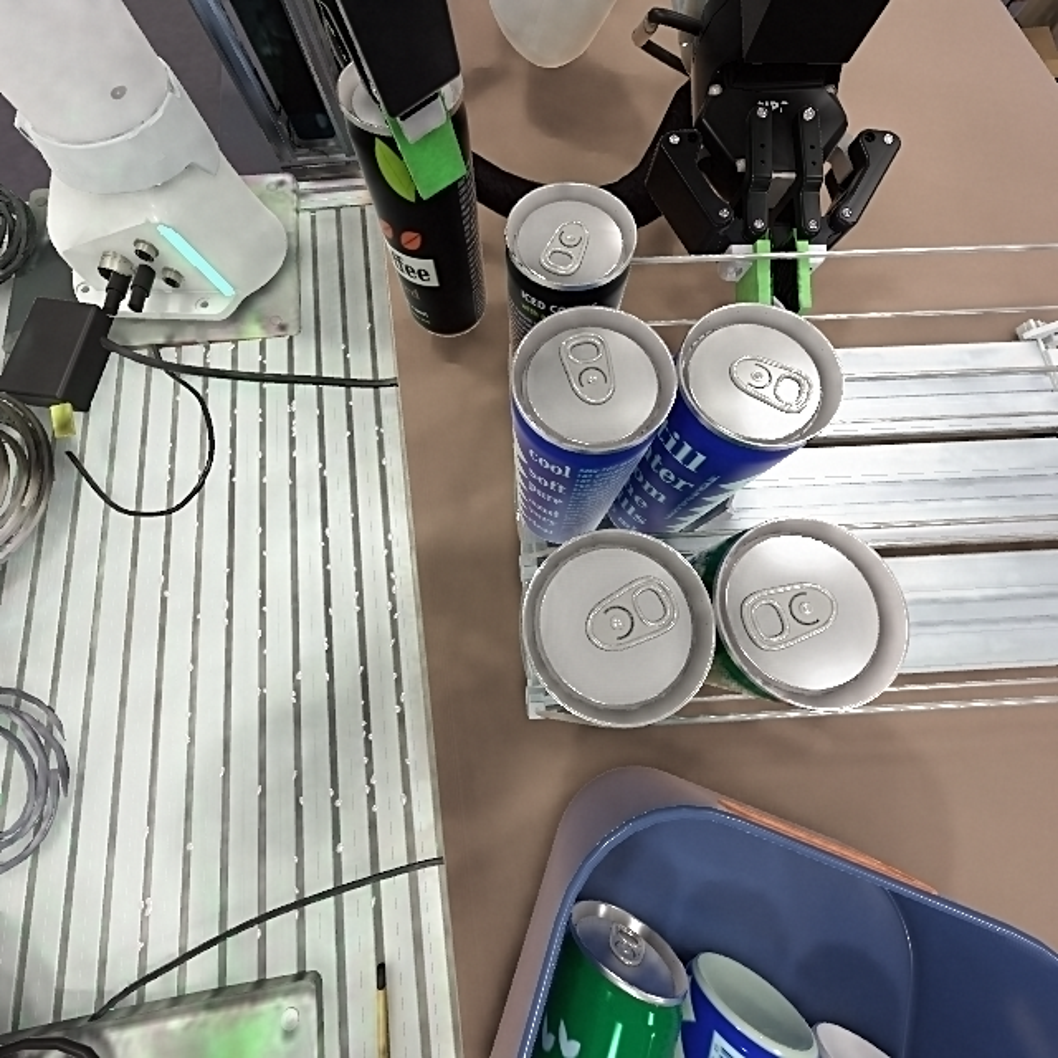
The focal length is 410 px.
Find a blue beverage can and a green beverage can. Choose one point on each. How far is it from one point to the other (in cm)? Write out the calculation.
Blue beverage can: at (610, 415), depth ≈ 13.0 cm
Green beverage can: at (804, 615), depth ≈ 11.4 cm
Difference across the image ≈ 7.8 cm
Depth difference = 13.0 − 11.4 = 1.6 cm
Distance = √(difference across the image² + depth difference²) = √(7.8² + 1.6²) = 8.0 cm
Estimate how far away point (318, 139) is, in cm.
133.9
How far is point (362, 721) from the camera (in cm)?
36.2
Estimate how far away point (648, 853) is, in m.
0.214
